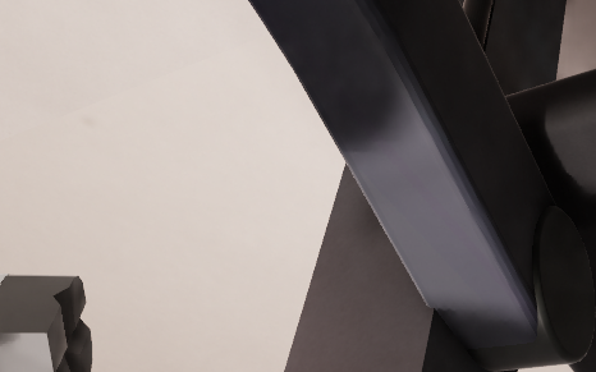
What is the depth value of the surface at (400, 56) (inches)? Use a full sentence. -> By my estimate, the surface at (400, 56) is 25.0 inches from the camera.
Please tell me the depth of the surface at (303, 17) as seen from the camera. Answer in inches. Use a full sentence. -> The range from the camera to the surface at (303, 17) is 24.7 inches.
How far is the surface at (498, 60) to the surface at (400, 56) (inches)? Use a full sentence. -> Measured point to point, the surface at (498, 60) and the surface at (400, 56) are 15.2 inches apart.
